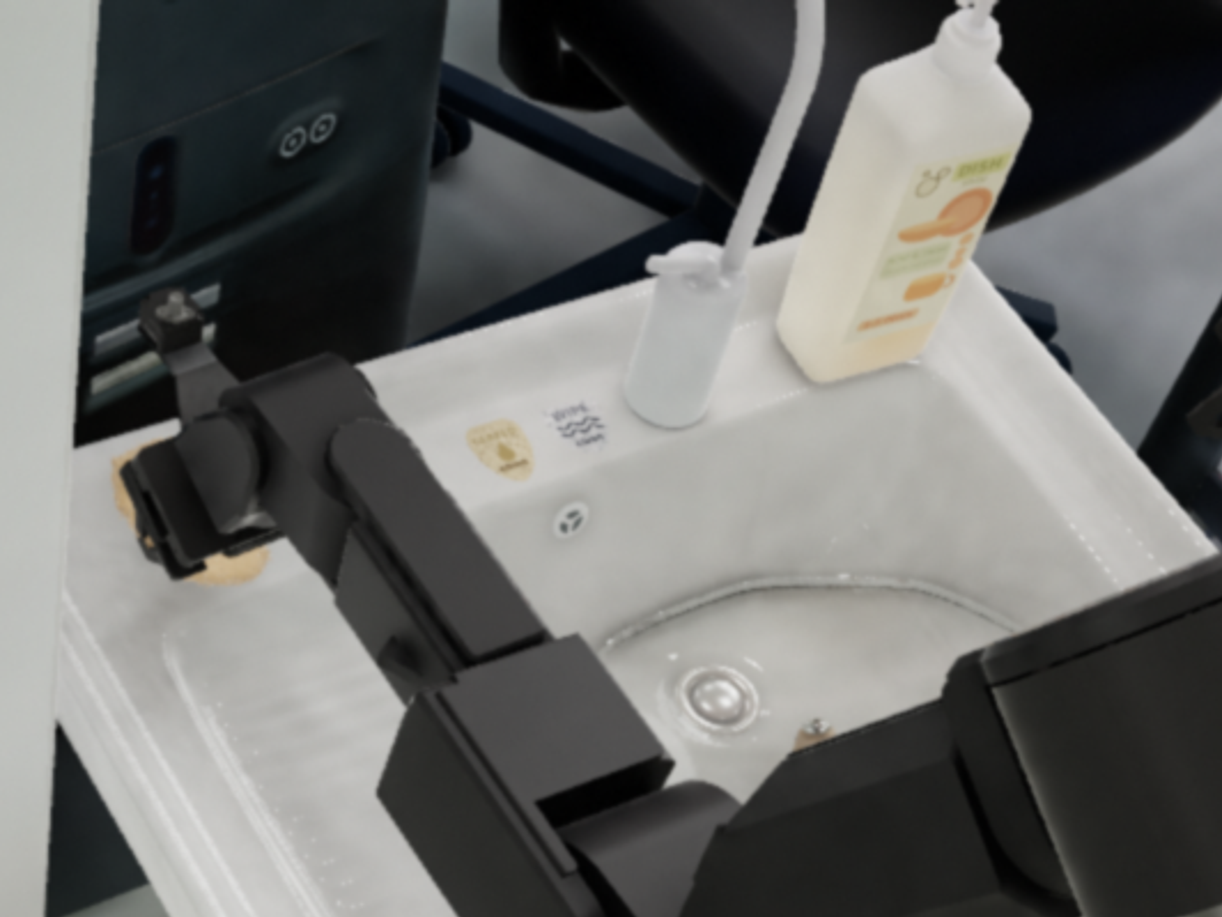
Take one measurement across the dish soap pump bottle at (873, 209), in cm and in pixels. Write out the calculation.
Real span ≈ 11.0 cm
Endpoints: (820, 186), (973, 252)
Span in the image = √((973 − 820)² + (252 − 186)²) = 167 px
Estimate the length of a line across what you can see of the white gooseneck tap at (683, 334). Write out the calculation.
Real span ≈ 5.4 cm
Endpoints: (643, 321), (726, 349)
Span in the image = √((726 − 643)² + (349 − 321)²) = 88 px
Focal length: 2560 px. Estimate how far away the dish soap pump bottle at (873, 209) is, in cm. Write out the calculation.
Depth = focal length × real span / span in the image = 2560 × 11.0 / 167 = 168.6 cm
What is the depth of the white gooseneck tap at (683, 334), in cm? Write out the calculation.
Depth = focal length × real span / span in the image = 2560 × 5.4 / 88 = 157.1 cm
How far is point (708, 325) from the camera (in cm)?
154.9
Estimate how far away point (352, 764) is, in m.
1.460
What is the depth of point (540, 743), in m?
1.147
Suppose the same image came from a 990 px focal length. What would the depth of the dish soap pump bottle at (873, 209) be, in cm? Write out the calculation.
Depth = focal length × real span / span in the image = 990 × 11.0 / 167 = 65.2 cm
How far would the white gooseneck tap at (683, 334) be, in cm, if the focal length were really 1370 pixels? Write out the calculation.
Depth = focal length × real span / span in the image = 1370 × 5.4 / 88 = 84.1 cm
